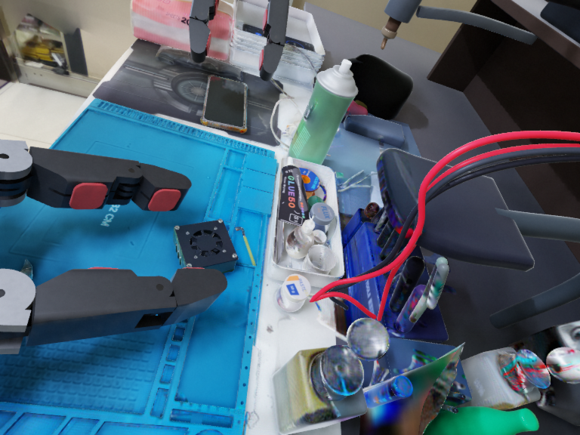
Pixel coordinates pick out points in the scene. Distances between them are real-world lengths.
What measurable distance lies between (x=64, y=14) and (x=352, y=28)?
4.349 feet

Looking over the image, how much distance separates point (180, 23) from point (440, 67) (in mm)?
861

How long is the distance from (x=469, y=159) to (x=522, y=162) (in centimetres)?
3.0

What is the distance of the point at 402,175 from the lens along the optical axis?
278 mm

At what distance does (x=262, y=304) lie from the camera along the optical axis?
384mm

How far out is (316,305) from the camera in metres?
0.406

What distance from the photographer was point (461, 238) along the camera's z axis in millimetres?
248

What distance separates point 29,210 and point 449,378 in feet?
1.520

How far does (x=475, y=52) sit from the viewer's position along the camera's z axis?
1030mm

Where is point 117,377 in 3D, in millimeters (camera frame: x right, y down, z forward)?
(-162, 151, 292)

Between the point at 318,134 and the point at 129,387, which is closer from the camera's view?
the point at 129,387

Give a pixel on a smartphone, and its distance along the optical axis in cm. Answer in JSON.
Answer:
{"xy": [223, 100], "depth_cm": 61.1}

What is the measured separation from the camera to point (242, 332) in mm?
353

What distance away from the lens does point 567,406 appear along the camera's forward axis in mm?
394

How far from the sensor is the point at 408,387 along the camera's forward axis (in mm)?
260

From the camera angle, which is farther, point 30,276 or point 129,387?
point 30,276

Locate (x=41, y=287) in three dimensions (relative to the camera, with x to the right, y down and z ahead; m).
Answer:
(-0.160, 0.045, 0.200)

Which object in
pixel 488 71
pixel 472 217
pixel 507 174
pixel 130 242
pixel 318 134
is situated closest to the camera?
pixel 472 217

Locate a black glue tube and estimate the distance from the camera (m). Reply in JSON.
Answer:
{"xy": [296, 213], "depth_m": 0.445}

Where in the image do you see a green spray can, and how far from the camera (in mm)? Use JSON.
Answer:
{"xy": [319, 109], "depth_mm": 472}

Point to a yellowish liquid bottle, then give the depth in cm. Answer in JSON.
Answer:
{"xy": [324, 387], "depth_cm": 25.1}
